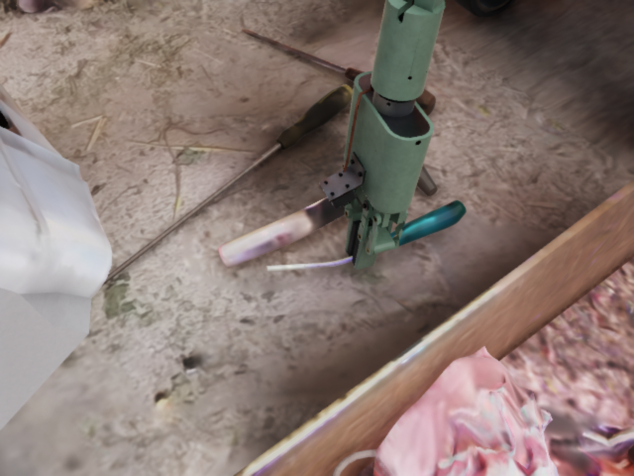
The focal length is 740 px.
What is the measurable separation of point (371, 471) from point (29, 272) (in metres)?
0.320

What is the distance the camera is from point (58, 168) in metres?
0.521

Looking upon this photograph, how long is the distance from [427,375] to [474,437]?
57mm

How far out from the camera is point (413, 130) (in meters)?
0.632

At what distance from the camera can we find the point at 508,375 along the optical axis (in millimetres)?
581

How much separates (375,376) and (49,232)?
0.234 m

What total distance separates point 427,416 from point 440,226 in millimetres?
304

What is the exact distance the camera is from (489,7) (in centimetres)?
107.3

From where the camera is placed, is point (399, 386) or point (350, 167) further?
point (350, 167)

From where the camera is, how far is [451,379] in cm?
55.9

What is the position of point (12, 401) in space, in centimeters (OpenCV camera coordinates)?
(-20.2, 10.8, 49.0)

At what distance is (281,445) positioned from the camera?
0.482 m

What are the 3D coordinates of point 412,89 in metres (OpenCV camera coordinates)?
(0.080, -0.124, 0.617)

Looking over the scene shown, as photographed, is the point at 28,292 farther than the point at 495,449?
No

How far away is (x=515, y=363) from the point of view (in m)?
0.664

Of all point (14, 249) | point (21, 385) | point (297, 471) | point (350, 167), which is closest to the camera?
point (14, 249)

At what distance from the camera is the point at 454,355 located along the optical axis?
1.905 ft
